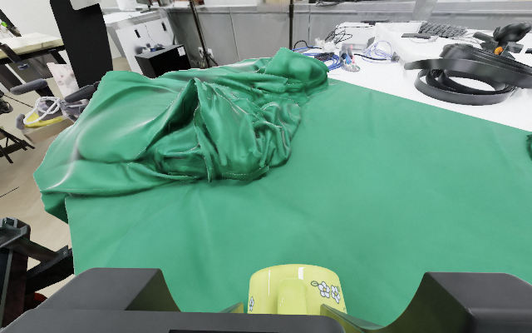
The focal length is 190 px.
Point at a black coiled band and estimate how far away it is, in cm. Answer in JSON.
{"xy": [460, 65], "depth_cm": 46.8}
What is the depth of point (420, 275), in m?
0.21
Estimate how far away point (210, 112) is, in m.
0.30
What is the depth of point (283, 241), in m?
0.26
